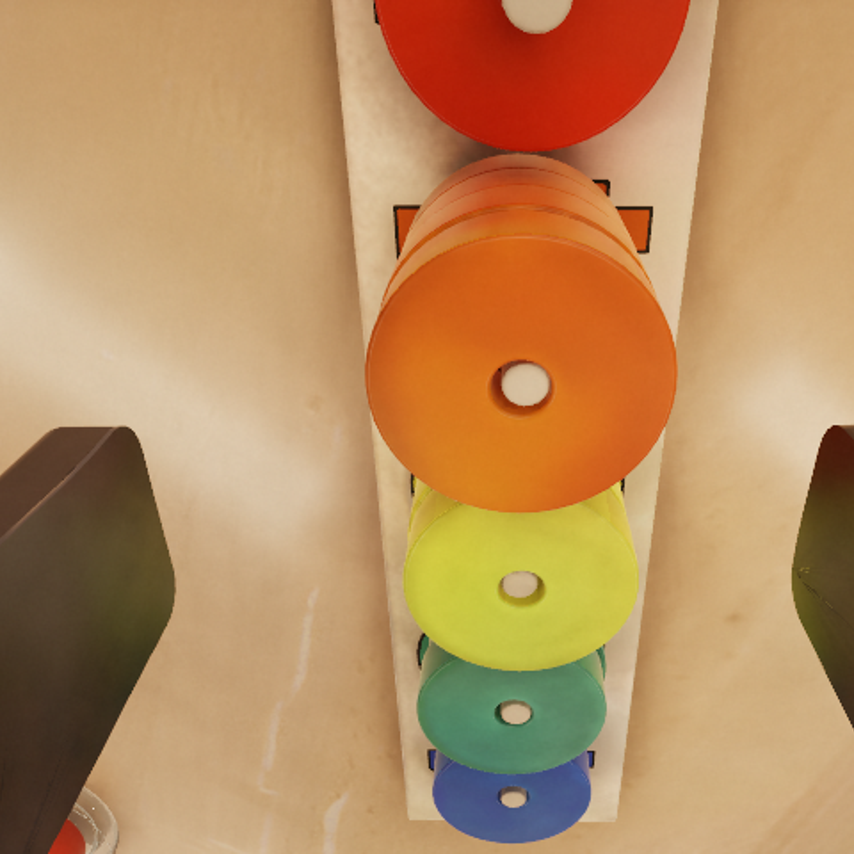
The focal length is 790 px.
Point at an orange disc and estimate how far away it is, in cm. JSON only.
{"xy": [566, 445], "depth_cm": 9.6}
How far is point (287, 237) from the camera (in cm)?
13.8
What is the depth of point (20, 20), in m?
0.121
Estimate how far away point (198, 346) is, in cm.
14.8
